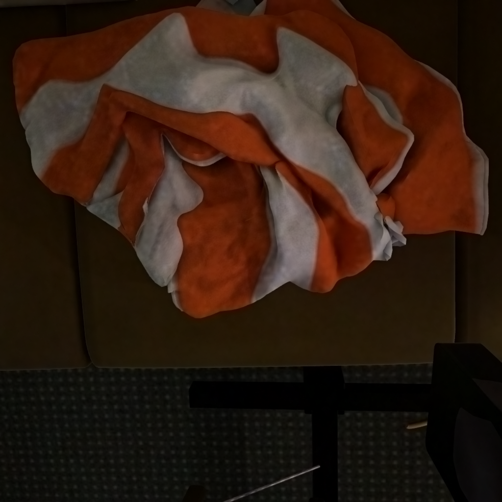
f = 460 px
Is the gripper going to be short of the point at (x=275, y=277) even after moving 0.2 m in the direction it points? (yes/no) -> Yes.
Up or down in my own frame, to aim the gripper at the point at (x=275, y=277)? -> Down.
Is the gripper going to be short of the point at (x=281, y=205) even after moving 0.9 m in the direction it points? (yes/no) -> No.
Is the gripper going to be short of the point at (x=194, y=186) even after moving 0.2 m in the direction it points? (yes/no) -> Yes.
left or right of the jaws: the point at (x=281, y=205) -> Right.
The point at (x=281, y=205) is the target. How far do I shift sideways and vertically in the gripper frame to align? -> Right 0.044 m, then down 0.028 m.
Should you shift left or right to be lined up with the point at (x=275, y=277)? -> Right.
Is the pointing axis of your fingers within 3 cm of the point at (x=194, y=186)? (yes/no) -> No.
